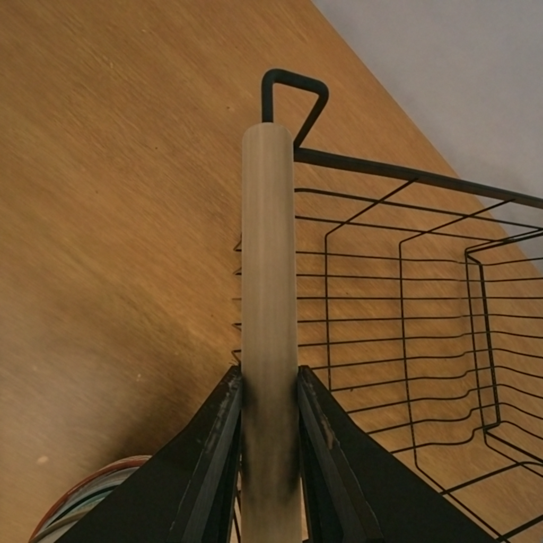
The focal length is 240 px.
- What's the camera depth reading for the surface at (x=482, y=115)?
- I'd estimate 14.0 inches.
- Any idea how far the bowl located at (x=119, y=477) is from the black wire dish rack located at (x=260, y=443)?
- I get 6.9 inches.
- How much farther than the surface at (x=16, y=536) is the surface at (x=513, y=277) from the camera?
- Looks like 9.9 inches.
- Tell me the distance from the camera to the black wire dish rack located at (x=260, y=443).
- The black wire dish rack located at (x=260, y=443) sits about 2.8 inches away.
- What's the as-the-crow-flies distance from the surface at (x=522, y=477) to the surface at (x=16, y=536)?
- Estimated: 25.9 inches.
- Give me the range from the camera to the bowl located at (x=119, y=477).
- I'd say 6.7 inches.
- How far into the scene is the surface at (x=522, y=477), counting from the camera?
- That's 15.4 inches.
- what is distance of the surface at (x=539, y=59) to the camera
- Estimated at 11.3 inches.
